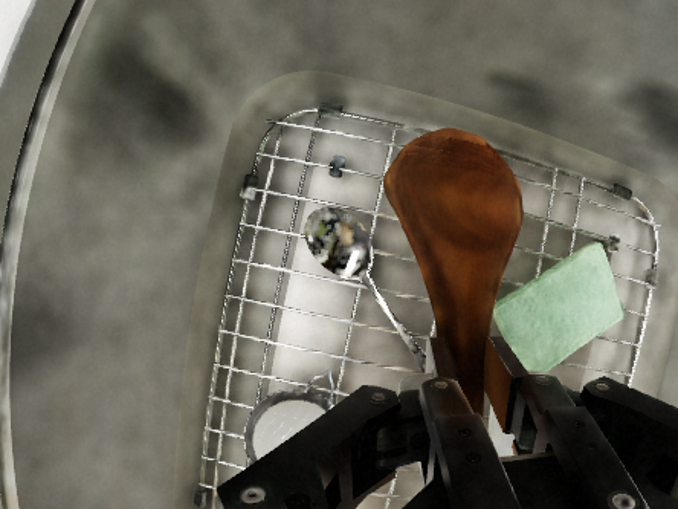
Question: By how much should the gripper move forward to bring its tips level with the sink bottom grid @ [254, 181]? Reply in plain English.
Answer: Around 0.157 m forward.

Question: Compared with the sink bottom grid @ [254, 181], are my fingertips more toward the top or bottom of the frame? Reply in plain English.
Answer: The fingertips are closer to the bottom edge than the sink bottom grid @ [254, 181].

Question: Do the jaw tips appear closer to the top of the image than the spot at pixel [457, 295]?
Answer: No.

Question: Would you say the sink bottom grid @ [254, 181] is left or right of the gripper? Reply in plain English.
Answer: Left, as far as I can tell.

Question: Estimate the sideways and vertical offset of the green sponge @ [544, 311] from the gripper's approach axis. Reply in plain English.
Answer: Move 0.091 m right and 0.027 m down.

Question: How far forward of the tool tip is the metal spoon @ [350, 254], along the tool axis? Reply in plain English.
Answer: The metal spoon @ [350, 254] is 0.149 m ahead.

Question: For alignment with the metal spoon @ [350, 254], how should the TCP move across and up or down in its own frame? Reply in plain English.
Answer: It's 0.055 m left and 0.011 m up.

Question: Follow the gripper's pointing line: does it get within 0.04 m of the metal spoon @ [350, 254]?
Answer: No

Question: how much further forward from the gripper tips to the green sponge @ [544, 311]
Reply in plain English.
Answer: 0.138 m more.

